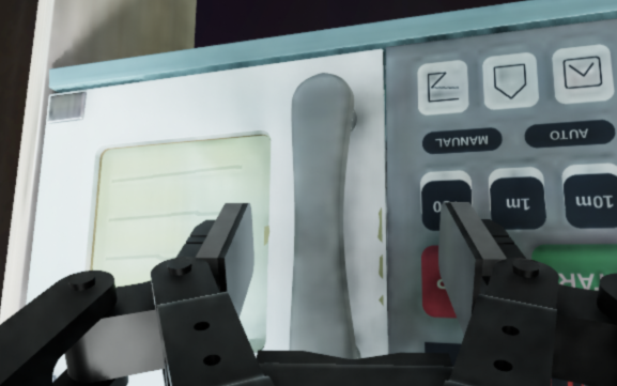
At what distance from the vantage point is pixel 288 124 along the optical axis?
20.1 cm

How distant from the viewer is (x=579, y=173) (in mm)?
169

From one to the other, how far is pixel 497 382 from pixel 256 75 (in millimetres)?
157

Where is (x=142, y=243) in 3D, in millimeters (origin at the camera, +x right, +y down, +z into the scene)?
(-64, 19, 216)

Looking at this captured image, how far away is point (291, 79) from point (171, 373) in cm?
14.3

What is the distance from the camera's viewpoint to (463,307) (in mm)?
132

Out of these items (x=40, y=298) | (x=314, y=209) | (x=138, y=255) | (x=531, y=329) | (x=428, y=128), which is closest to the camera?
(x=531, y=329)

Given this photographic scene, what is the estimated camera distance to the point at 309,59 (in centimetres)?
20.3

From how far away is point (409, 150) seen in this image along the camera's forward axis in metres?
0.186

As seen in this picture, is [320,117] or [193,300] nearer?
[193,300]

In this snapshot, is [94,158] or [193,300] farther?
[94,158]

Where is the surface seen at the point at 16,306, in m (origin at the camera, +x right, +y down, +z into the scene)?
(-0.117, 0.045, 0.223)

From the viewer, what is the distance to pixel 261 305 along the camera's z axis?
0.646 feet

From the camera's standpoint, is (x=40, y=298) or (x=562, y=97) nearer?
(x=40, y=298)

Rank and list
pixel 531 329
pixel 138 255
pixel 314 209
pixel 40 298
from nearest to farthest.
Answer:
pixel 531 329 < pixel 40 298 < pixel 314 209 < pixel 138 255

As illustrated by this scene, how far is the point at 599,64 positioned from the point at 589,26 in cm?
1.3

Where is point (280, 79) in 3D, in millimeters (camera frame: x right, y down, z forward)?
(-10, -42, 205)

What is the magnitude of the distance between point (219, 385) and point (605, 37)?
0.160 m

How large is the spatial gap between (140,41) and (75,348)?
0.233 metres

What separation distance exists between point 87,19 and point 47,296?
199 mm

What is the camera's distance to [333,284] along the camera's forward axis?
0.516 ft

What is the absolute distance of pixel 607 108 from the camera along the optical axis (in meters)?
0.169

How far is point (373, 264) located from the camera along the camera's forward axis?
7.22 inches
